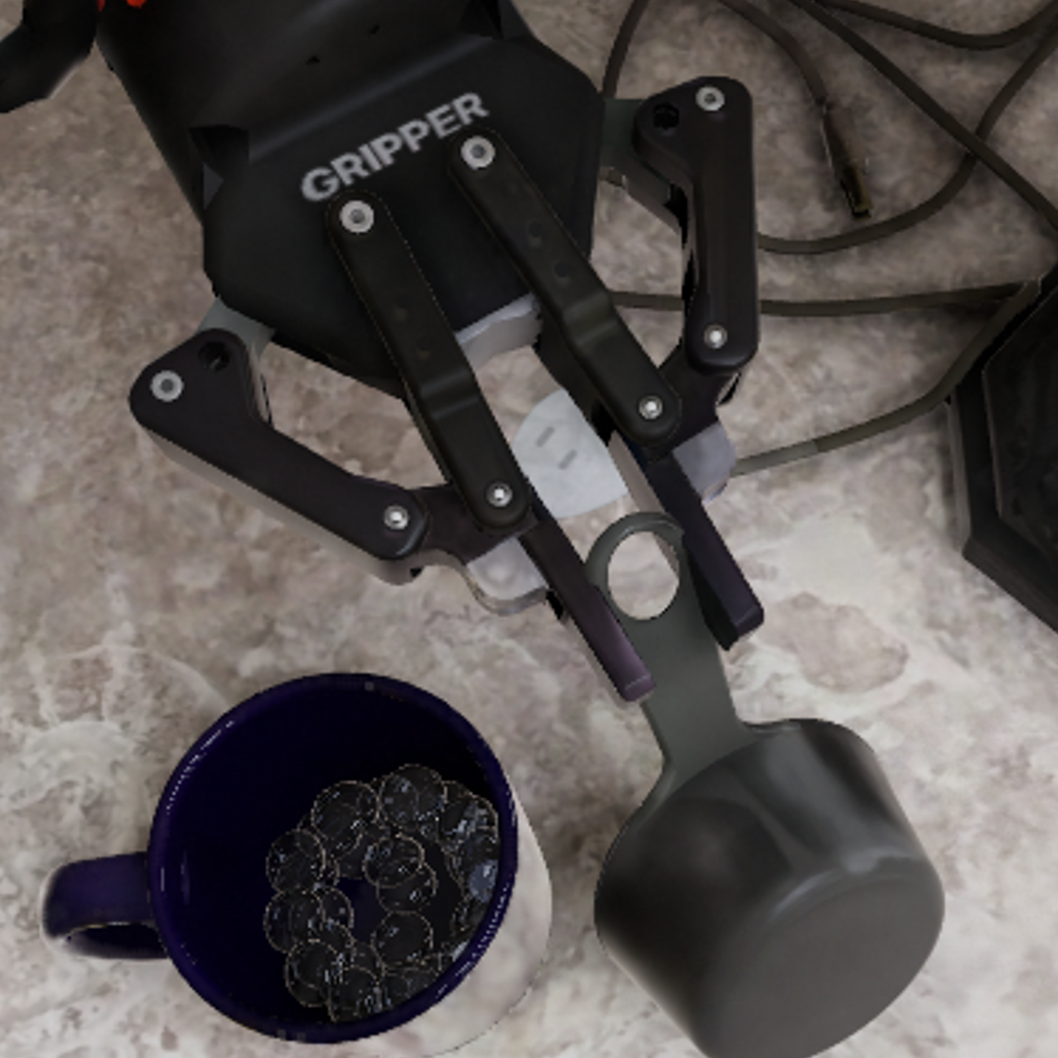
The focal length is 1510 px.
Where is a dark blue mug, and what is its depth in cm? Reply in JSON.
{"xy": [222, 875], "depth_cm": 37.3}
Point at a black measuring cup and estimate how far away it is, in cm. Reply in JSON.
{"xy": [759, 892], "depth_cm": 32.3}
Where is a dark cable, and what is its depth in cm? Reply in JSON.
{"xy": [847, 165], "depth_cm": 47.7}
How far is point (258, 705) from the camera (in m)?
0.345
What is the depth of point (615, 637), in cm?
27.8
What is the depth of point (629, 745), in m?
0.438
